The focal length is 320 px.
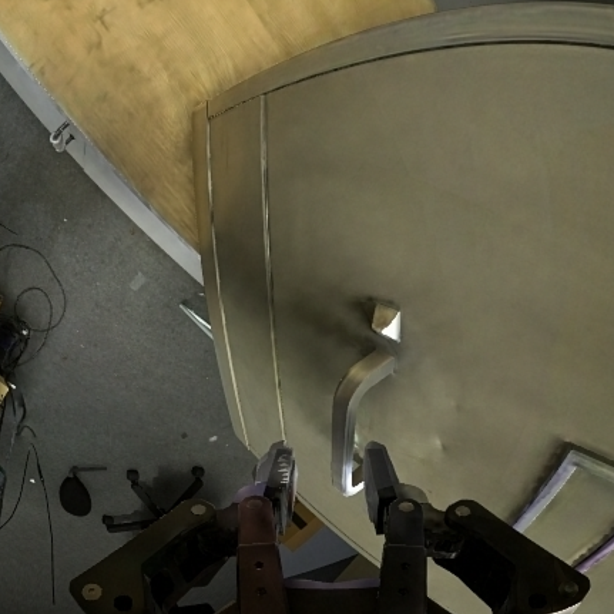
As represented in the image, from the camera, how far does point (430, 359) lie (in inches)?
4.80

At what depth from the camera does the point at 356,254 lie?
13.8cm

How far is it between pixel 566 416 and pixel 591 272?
5.1 centimetres

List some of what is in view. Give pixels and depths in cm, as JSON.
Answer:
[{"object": "chair", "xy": [160, 513], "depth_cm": 127.9}]

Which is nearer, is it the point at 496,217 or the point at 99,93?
the point at 496,217

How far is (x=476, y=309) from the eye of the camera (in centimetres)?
10.0

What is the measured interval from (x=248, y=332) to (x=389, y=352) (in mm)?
142

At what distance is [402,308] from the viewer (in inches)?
4.98

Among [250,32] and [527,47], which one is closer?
[527,47]

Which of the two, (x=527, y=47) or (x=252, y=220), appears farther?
(x=252, y=220)

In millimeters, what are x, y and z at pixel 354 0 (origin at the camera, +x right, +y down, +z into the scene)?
(55, -417, 281)

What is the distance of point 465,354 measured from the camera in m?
0.11

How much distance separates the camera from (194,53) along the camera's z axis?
8.33 inches

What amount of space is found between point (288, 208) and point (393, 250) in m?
0.07

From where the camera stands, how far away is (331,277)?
6.13 inches

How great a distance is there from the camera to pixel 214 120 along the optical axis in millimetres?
209

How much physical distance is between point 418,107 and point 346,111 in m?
0.04

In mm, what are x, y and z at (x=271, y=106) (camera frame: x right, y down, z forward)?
(-22, -113, 152)
